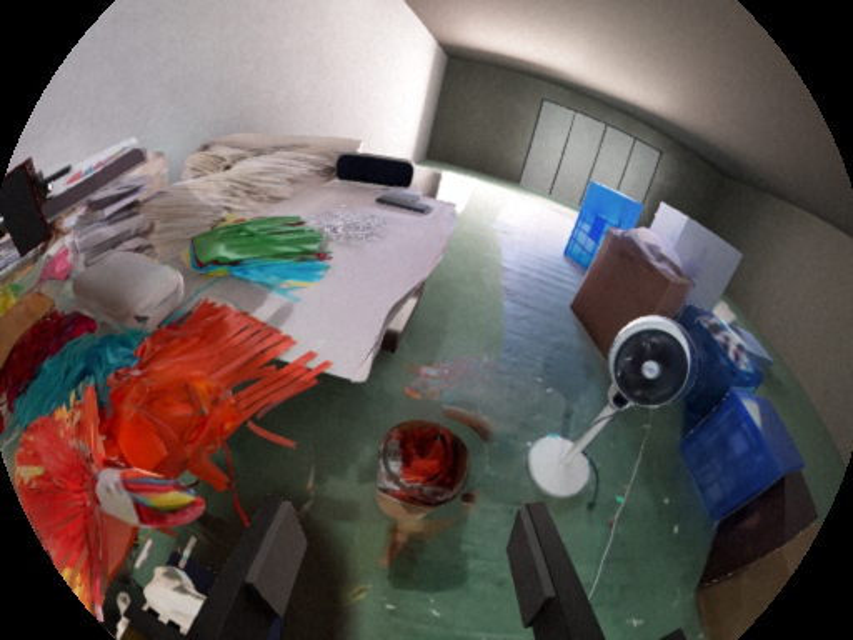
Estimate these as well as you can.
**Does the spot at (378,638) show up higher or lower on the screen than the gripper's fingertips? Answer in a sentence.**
The spot at (378,638) is lower in the 2D image.

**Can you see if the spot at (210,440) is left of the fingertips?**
Yep.

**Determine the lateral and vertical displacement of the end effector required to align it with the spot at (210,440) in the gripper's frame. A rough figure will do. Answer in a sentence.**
Move 8 inches to the left and 3 inches down.

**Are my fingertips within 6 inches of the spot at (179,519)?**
Nope.

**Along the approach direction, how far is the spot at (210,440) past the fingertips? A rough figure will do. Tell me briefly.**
5 inches or so.

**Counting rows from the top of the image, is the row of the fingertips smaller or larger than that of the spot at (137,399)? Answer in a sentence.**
The row number is larger for the fingertips.

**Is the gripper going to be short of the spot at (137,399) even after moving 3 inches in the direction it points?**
Yep.

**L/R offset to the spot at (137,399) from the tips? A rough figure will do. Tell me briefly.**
Maybe 11 inches to the left.

